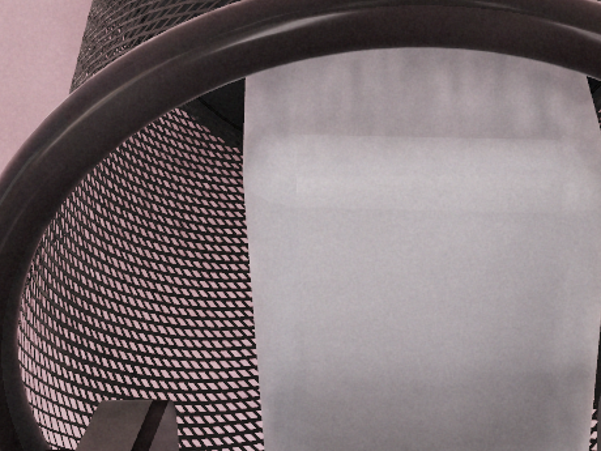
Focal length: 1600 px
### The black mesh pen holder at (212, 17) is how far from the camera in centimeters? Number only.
13.7

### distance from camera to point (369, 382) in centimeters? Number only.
16.5

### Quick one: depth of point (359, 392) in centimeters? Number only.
16.6

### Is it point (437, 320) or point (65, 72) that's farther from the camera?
point (65, 72)

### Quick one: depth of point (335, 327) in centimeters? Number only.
16.1

